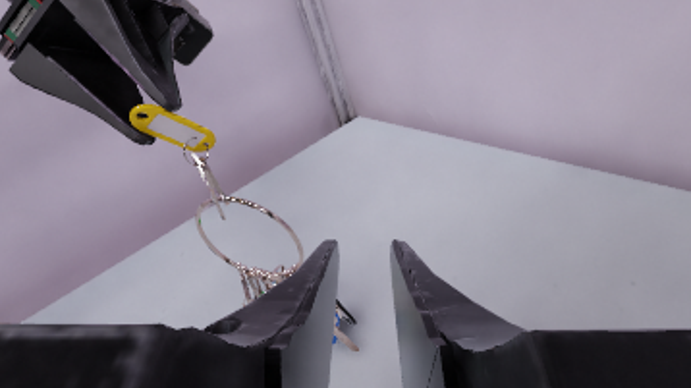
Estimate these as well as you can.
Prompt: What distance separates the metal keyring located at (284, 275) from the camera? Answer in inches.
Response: approximately 11.9 in

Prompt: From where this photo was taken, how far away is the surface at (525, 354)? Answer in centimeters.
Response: approximately 3.2 cm

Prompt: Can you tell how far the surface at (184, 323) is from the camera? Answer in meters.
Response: approximately 0.411 m

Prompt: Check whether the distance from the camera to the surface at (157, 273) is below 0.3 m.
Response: no

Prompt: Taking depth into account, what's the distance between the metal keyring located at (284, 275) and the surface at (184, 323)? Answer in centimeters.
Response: approximately 17.3 cm

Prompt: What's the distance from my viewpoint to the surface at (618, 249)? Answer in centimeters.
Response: approximately 31.8 cm

